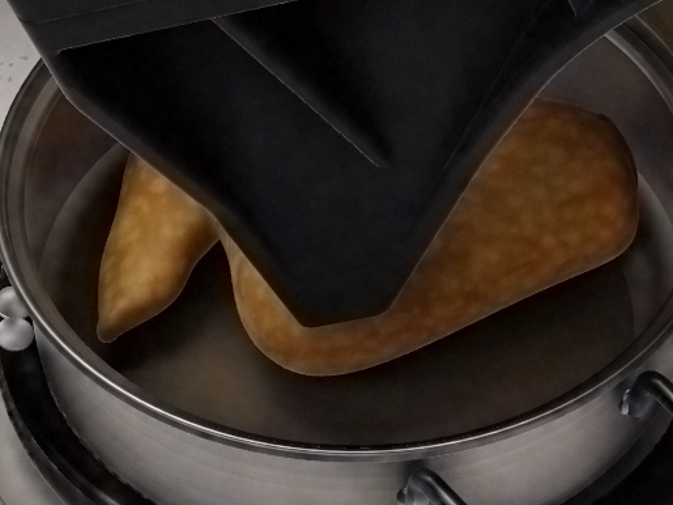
> Depth of point (x=405, y=135) from the viewer in millimeters? Just the number.
596
> Please report the distance between the lens and point (x=319, y=79). [millimeters] Just the number.
581
> Looking at this photo, what's the depth of point (x=410, y=164) in millimeters? Just the number.
600
> From where this photo was taken, how far away is point (x=646, y=304) in millimeters? Just the number.
672
